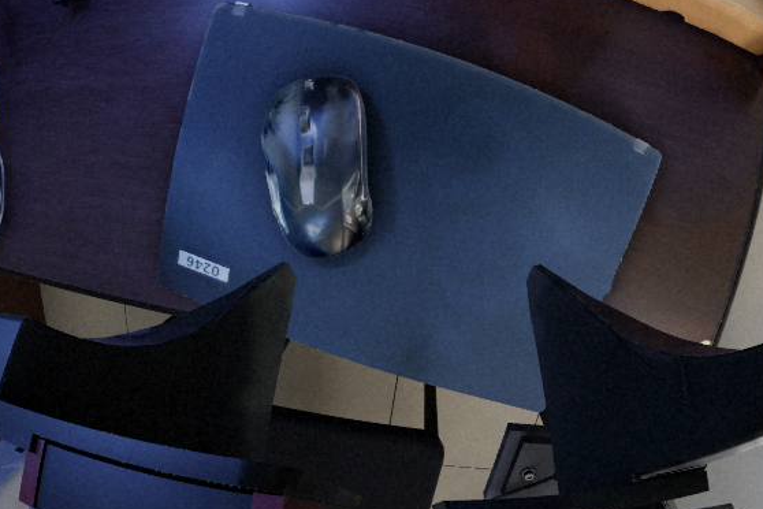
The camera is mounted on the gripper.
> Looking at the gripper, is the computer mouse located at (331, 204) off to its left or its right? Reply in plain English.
To line up with the computer mouse located at (331, 204), the gripper must shift left.
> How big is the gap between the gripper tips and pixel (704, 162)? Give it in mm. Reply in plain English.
Pixel (704, 162) sits 297 mm from the gripper's fingertips.
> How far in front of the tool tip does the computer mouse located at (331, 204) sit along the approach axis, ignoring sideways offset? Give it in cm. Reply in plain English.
Moving straight along its axis, the tool tip reaches the level of the computer mouse located at (331, 204) after 8.7 cm.
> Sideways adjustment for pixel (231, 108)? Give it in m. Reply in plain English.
Seen from the wrist camera, pixel (231, 108) is offset from the fingertips by 0.129 m left.
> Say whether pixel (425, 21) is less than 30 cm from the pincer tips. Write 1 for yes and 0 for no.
1
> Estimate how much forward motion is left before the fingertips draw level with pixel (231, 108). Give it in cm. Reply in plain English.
The forward offset of pixel (231, 108) from the gripper's fingertips along the gripper's pointing direction is 15.8 cm.
